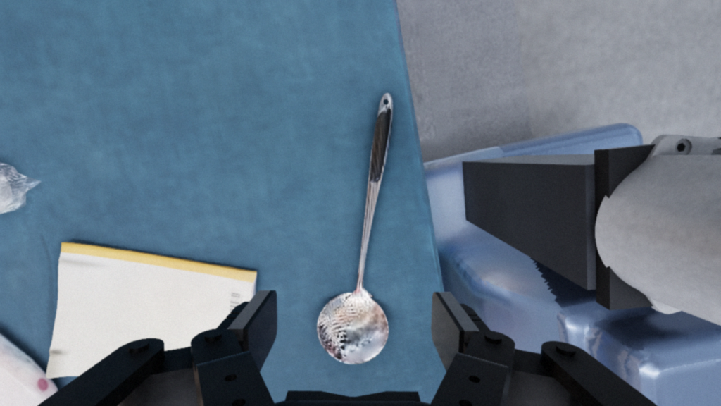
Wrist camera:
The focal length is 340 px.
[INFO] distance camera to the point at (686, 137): 13.0 inches
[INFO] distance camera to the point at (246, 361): 3.1 inches
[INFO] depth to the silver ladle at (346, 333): 14.2 inches
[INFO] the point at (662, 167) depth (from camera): 12.4 inches
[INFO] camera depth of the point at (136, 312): 14.6 inches
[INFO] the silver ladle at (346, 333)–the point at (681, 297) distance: 12.3 inches
